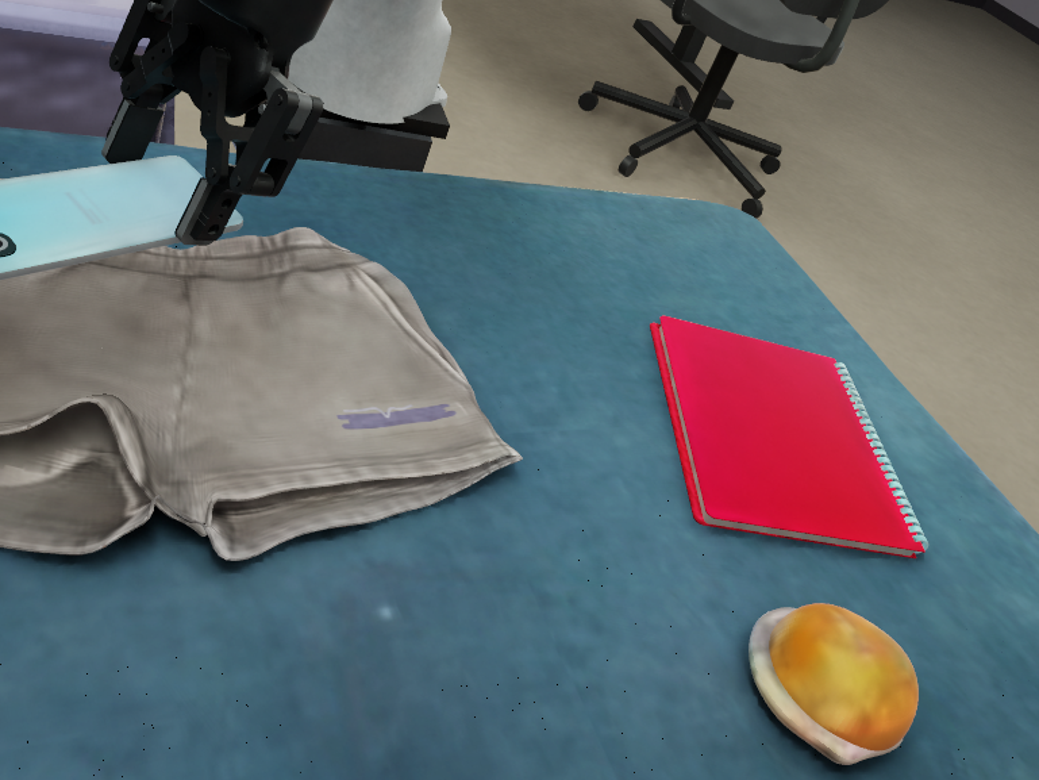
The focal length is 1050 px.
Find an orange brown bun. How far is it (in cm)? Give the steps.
Location: (850, 717)
Opposite edges: (792, 731), (872, 623)
Apparent size = √((872 − 792)² + (731 − 623)²) = 134 px
True size ≈ 7.4 cm
Distance = focal length × true size / apparent size = 1050 × 7.4 / 134 = 58.0 cm
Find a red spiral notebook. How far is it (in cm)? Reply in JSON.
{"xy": [758, 421], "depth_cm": 77.2}
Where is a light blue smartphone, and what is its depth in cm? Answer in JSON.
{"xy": [107, 215], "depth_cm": 54.4}
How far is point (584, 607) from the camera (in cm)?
58.7
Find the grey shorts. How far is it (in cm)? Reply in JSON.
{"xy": [254, 423], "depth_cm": 60.2}
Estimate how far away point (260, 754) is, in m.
0.457
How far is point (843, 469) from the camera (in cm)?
75.8
